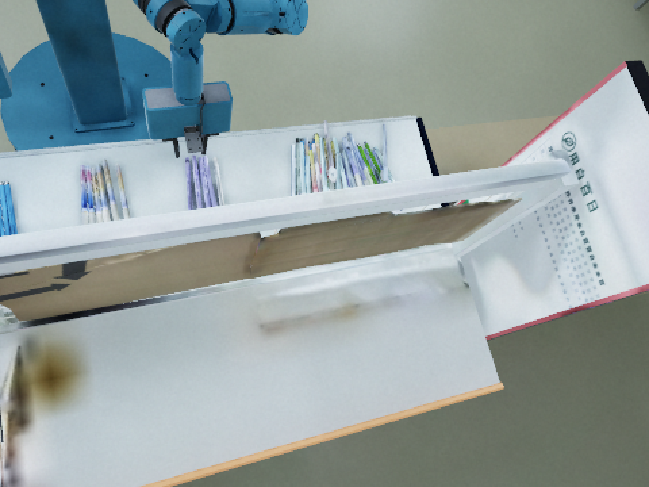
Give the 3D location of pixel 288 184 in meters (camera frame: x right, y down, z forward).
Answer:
(-0.075, -0.123, 1.130)

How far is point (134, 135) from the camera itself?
1.712 metres

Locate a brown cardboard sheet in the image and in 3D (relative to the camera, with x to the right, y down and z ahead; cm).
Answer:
(281, 253), at (-6.8, 1.6, 87.0)

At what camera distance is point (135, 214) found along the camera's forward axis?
103.6 cm

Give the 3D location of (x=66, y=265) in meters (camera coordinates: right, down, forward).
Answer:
(-0.335, 0.029, 0.713)

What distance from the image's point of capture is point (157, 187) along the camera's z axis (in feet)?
3.486

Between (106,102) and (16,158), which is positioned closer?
(16,158)

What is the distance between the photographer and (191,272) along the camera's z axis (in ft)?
2.907

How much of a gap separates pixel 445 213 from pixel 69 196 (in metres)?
0.687

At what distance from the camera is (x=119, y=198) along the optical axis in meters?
1.038

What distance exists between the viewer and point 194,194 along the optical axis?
1.075 m

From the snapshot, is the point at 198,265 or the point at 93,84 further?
the point at 93,84

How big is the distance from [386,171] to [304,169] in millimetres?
178

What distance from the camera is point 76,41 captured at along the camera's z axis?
1329mm

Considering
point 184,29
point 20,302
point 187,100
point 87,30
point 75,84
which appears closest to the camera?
point 184,29

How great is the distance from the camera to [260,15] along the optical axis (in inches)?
35.36

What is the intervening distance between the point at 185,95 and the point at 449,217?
47.7cm

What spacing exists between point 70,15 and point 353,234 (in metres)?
0.886
